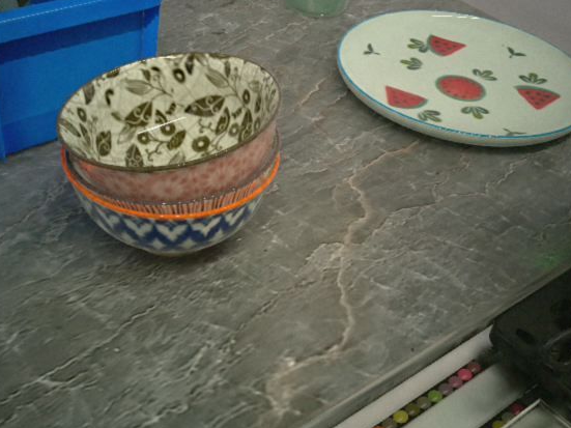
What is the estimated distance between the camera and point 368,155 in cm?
52.5

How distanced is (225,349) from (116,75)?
168 mm

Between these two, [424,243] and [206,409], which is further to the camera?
[424,243]

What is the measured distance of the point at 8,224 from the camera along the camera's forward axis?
0.435 m

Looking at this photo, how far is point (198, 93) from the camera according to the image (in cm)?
43.9

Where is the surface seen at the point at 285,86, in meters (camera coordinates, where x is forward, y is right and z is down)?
(0.588, 0.000, -0.101)

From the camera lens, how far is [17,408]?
340mm

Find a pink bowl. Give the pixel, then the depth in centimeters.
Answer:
[231, 104], 43.3 centimeters

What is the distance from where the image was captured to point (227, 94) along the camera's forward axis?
1.420 feet

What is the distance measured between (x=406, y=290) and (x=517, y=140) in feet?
0.550

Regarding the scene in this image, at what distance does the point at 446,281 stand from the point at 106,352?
19.5 cm

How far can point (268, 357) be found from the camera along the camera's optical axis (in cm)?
37.7

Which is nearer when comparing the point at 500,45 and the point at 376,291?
the point at 376,291

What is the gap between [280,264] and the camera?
0.430 m

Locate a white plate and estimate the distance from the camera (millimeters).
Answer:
[487, 98], 591 millimeters

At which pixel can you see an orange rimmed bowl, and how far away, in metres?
(215, 223), 0.378 metres

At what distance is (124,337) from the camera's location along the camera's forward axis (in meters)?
0.378

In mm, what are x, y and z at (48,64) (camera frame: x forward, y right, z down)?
(465, -148, -93)

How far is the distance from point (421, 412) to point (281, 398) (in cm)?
6.9

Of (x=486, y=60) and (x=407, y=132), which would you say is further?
(x=486, y=60)
